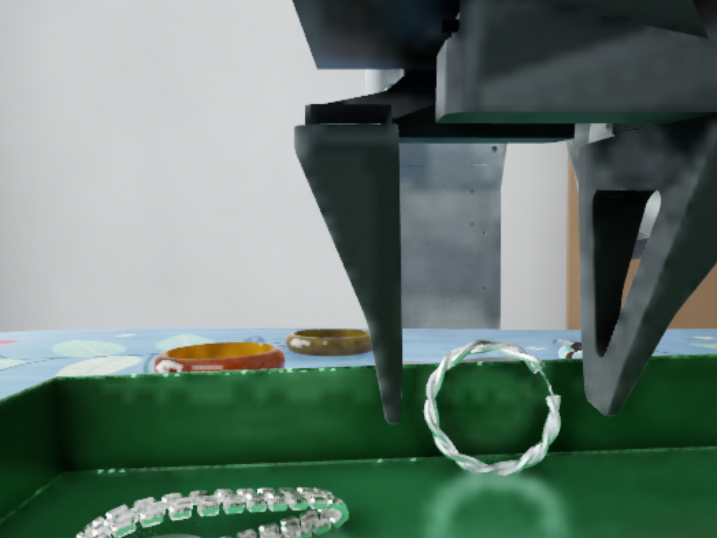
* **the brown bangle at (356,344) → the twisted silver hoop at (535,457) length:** 249mm
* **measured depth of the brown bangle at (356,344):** 408mm
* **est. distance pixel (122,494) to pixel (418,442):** 92mm
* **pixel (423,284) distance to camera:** 772mm
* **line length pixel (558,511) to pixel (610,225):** 80mm
